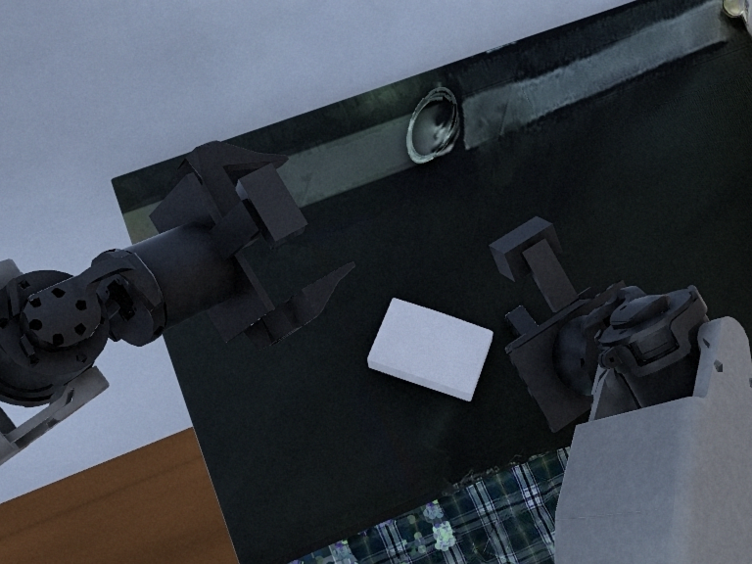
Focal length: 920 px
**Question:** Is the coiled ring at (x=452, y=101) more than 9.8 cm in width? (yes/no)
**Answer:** no

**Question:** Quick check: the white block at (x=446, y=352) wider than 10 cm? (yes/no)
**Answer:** no

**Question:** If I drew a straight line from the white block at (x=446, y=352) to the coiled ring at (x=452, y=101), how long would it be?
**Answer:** 26.2 cm

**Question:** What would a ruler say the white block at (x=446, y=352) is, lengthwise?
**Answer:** 9.1 cm

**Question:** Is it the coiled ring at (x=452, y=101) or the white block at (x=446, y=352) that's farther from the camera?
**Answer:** the coiled ring

